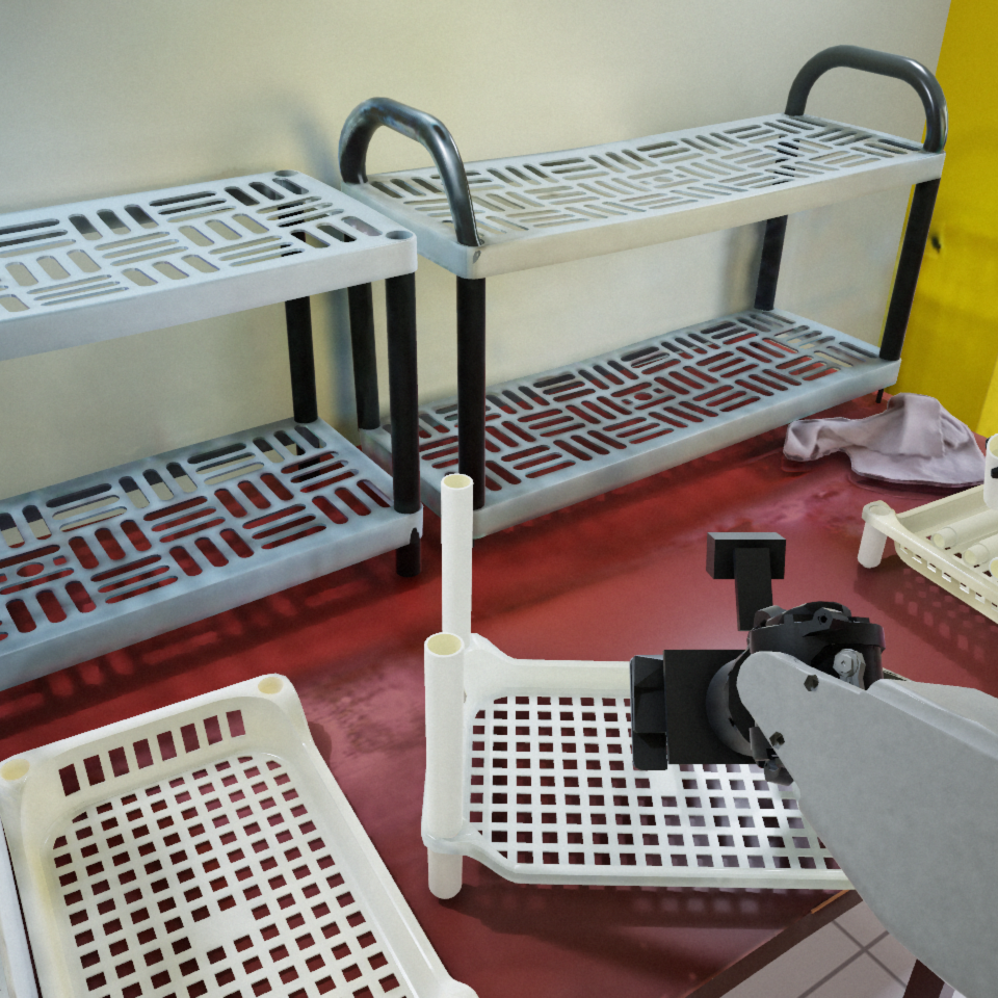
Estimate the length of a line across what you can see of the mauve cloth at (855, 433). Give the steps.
Physical span ~ 20.2 cm
Edges: (787, 427), (977, 444)
Span in the image = sqrt((977 - 787)**2 + (444 - 427)**2) = 191 px
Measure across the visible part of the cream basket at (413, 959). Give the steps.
Physical span ~ 19.0 cm
Edges: (25, 917), (368, 836)
Span in the image = sqrt((368 - 25)**2 + (917 - 836)**2) = 352 px
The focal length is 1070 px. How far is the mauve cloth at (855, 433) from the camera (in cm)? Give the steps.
Distance from the camera = focal length * physical span / span in the image = 1070 * 20.2 / 191 = 113.2 cm
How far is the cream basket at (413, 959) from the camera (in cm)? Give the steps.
Distance from the camera = focal length * physical span / span in the image = 1070 * 19.0 / 352 = 57.8 cm
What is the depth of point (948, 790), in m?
0.401
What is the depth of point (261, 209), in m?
0.810
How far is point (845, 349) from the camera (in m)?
1.196
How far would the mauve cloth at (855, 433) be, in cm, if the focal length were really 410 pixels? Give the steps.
Distance from the camera = focal length * physical span / span in the image = 410 * 20.2 / 191 = 43.4 cm
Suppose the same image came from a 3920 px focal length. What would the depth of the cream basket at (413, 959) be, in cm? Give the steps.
Distance from the camera = focal length * physical span / span in the image = 3920 * 19.0 / 352 = 211.6 cm
